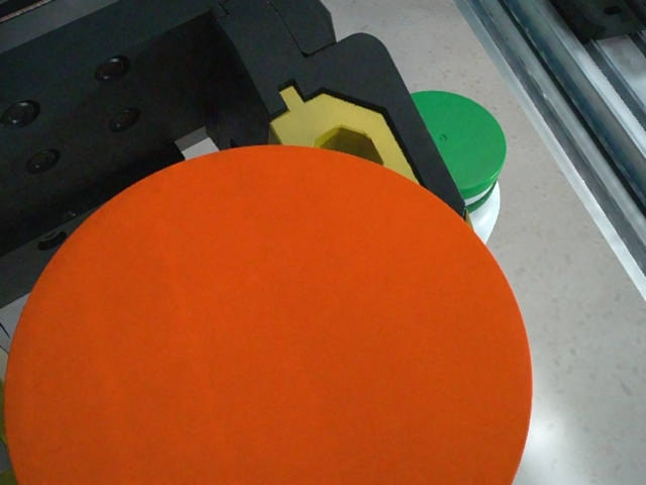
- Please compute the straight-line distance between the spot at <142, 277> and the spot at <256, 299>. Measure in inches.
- The actual distance between the spot at <142, 277> and the spot at <256, 299> is close to 0.5 in.
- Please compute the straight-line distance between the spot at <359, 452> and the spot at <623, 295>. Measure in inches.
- The actual distance between the spot at <359, 452> and the spot at <623, 295> is close to 11.1 in.
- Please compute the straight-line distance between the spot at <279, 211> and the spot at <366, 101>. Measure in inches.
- The actual distance between the spot at <279, 211> and the spot at <366, 101> is close to 2.1 in.
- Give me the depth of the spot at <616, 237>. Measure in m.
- The spot at <616, 237> appears at a camera distance of 0.353 m.
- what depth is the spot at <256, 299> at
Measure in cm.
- From the lens, the spot at <256, 299> is about 7.1 cm away.
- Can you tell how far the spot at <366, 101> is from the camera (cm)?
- Looking through the camera, the spot at <366, 101> is about 12.4 cm away.
